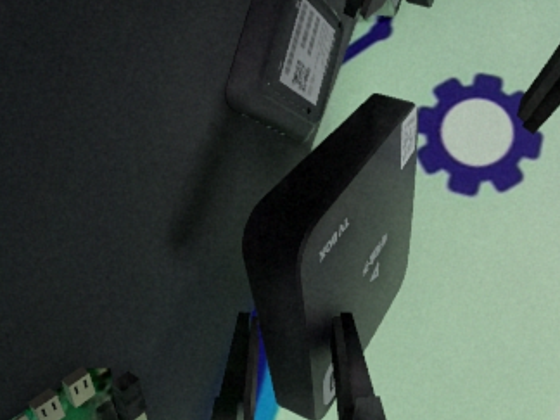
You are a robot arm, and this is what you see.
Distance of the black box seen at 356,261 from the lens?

0.161 m

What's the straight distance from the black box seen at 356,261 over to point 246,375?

0.059 m

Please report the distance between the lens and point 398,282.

0.236 m

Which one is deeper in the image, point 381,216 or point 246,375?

point 381,216

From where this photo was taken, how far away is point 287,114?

0.286 m

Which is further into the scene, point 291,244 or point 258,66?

point 258,66

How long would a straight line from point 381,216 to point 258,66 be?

0.123 m

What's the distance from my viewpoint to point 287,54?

0.261 m

